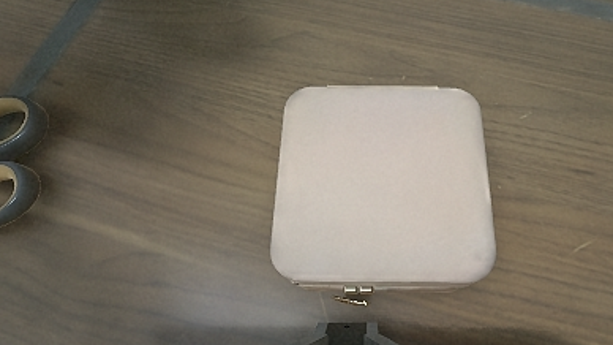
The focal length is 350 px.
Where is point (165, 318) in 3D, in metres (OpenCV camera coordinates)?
(-0.073, 0.079, 0.192)

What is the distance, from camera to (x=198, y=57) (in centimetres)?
26.6

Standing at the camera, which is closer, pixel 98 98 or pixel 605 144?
pixel 605 144

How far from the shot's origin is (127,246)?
0.702ft

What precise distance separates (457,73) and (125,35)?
234 mm

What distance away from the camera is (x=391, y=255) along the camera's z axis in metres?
0.141

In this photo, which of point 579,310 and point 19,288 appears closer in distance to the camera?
point 579,310

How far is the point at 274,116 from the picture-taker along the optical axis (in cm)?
23.7

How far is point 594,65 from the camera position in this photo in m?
0.216

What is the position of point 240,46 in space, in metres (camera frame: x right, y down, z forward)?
(-0.041, -0.085, 0.265)

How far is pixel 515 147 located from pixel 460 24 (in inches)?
4.04

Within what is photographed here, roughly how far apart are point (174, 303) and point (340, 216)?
10.9cm

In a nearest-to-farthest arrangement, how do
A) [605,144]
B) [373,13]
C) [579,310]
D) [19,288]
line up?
[579,310] < [605,144] < [19,288] < [373,13]

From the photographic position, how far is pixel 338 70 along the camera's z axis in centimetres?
24.5

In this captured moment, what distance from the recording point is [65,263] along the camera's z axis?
0.706ft

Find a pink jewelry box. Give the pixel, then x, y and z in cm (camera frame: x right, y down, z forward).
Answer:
[368, 206], at (2.9, 1.6, 15.1)

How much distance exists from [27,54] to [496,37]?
1.072 ft

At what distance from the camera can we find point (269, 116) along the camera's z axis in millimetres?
237
